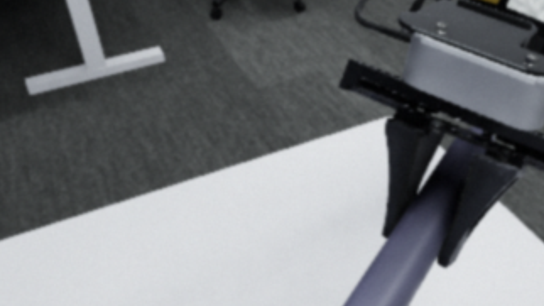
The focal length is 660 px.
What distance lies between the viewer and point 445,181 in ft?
1.31

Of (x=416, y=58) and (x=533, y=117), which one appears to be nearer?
(x=533, y=117)

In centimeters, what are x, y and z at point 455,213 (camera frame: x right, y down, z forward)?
(11.0, 3.7, 39.1)

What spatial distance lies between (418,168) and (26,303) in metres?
0.50

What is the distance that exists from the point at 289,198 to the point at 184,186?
13.6cm

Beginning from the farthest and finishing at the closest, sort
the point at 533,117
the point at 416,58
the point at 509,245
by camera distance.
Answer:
the point at 509,245 > the point at 416,58 > the point at 533,117

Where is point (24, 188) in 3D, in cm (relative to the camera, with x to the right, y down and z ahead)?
(-73.2, 10.5, 213.7)

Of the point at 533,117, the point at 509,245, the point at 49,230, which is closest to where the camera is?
the point at 533,117

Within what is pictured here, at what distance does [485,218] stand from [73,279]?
0.46 metres

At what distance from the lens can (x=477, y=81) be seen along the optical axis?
0.957 feet

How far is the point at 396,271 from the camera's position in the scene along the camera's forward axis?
35.8 centimetres

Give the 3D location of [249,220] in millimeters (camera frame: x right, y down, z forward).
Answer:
(-25, 79, 795)

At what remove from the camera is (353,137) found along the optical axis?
2.967 feet

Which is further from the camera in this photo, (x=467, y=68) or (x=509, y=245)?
(x=509, y=245)

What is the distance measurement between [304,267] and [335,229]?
0.07m

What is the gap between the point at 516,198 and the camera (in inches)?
72.72

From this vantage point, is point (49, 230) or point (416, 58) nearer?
point (416, 58)

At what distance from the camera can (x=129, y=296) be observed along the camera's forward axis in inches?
28.45

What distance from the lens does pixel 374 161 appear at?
0.86 metres

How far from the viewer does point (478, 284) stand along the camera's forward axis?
674 mm

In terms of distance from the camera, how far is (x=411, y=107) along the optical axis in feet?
1.30

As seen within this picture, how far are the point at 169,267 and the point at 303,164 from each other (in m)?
0.22

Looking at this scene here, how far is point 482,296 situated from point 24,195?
172.6 centimetres
